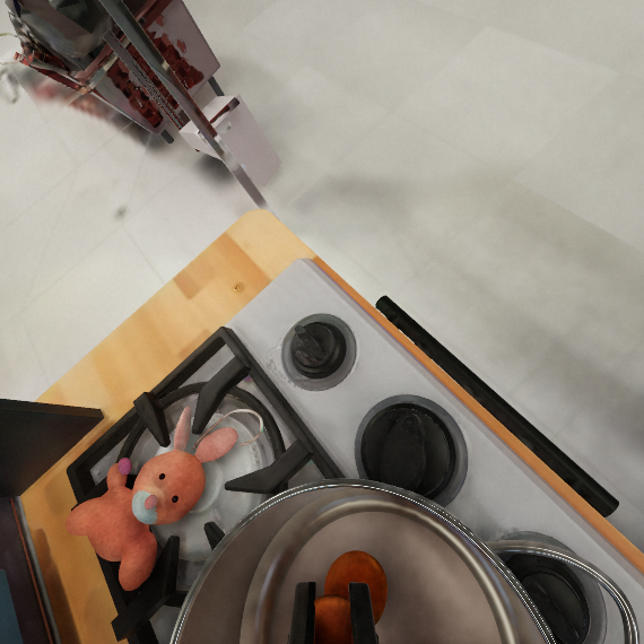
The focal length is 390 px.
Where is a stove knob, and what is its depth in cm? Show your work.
Location: (323, 348)
Edge pixels: (290, 350), (346, 350)
Apparent size = 346 - 290 = 56 px
Actual size ≈ 3.5 cm
Depth = focal length × actual size / apparent size = 390 × 3.5 / 56 = 24.4 cm
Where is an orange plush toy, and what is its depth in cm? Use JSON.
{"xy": [102, 519], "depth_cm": 20.3}
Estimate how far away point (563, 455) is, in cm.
25.2
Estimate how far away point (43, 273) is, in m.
1.224
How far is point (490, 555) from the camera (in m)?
0.121
